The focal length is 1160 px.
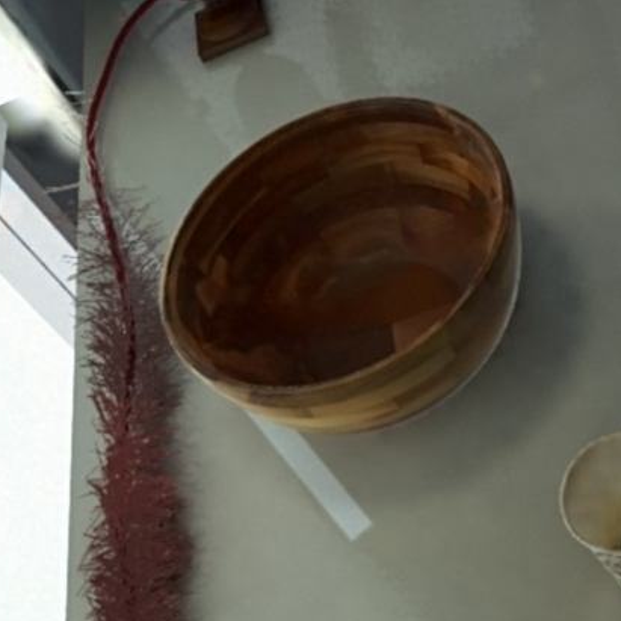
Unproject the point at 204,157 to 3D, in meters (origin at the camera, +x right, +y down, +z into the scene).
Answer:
(-0.117, -0.169, 1.280)

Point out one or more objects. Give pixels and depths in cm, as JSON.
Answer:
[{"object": "large wooden bowl", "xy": [322, 331], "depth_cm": 104.1}, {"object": "red tinsel garland", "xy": [132, 570], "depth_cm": 94.7}]

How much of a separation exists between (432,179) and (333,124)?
0.101 metres

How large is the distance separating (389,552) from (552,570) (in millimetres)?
129

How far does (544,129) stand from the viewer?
3.593 ft

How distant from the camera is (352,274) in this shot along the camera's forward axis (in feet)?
3.496

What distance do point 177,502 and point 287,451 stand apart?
0.349 feet

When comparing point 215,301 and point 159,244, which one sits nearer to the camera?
point 215,301

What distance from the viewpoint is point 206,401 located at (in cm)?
106.8

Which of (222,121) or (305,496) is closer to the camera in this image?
(305,496)

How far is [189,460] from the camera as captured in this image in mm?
1035

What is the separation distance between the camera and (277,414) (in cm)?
87.5

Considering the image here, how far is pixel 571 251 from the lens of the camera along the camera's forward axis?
0.997 meters

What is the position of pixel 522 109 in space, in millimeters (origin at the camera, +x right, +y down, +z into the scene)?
(208, -198, 1123)

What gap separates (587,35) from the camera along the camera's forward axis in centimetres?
114.8

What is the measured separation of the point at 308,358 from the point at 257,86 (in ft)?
1.381

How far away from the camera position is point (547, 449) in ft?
2.937
